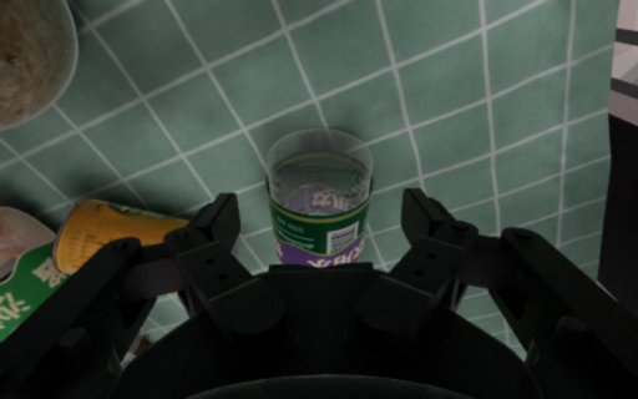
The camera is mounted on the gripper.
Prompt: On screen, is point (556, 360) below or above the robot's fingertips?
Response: In the image, point (556, 360) is below the robot's fingertips.

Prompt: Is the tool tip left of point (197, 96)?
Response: No.

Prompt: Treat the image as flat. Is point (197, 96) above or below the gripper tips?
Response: In the image, point (197, 96) is above the gripper tips.

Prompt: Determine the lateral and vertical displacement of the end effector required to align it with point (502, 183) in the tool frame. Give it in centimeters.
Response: Go 12.9 cm to the right and 1.1 cm down.

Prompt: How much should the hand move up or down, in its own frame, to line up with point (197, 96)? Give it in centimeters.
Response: It's 4.9 cm up.

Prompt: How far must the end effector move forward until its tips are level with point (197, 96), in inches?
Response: Approx. 1.6 in.

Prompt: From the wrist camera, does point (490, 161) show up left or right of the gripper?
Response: Going by the photo, right.

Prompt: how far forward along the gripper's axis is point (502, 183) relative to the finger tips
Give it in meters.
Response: Approximately 0.058 m.

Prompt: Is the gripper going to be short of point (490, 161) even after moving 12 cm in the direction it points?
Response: No.

